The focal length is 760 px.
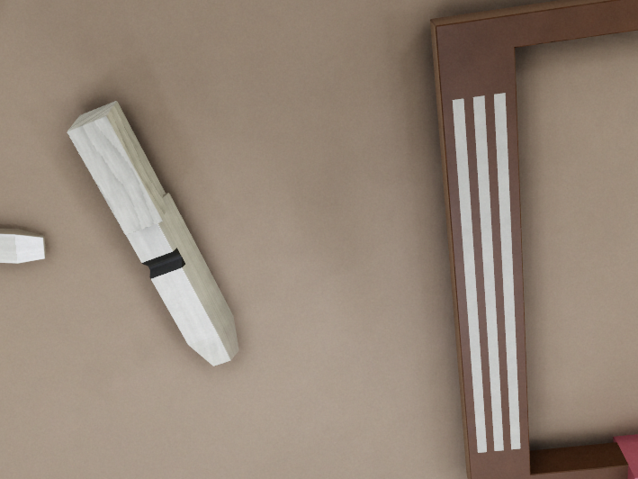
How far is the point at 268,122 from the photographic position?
217mm

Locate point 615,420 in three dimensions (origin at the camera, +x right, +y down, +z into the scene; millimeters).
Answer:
(103, 63, 264)

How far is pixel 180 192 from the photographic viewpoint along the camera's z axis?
0.740 ft

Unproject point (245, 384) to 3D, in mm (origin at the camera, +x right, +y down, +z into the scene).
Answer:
(-25, 49, 255)

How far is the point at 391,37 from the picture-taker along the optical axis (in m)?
0.208

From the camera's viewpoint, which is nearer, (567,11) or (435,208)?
(567,11)

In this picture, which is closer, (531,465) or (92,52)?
(92,52)

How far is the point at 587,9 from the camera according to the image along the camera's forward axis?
0.192 meters

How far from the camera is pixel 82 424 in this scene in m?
0.261

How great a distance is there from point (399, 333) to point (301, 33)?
10.1 cm

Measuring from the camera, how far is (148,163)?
219 millimetres

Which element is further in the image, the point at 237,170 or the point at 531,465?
the point at 531,465

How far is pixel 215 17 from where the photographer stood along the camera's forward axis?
20.5 cm

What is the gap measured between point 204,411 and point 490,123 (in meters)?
0.136

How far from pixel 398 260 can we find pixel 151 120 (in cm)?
8.6

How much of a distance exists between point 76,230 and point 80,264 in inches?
0.46

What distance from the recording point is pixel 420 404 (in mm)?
260
